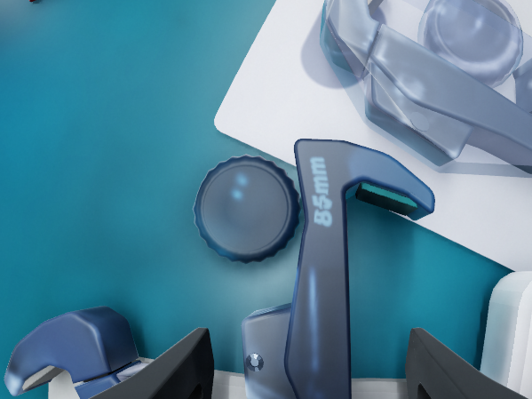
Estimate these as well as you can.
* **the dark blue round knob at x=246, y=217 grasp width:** 1.2 inches.
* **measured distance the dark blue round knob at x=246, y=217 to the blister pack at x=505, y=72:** 3.4 inches.
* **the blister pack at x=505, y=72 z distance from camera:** 4.9 inches.
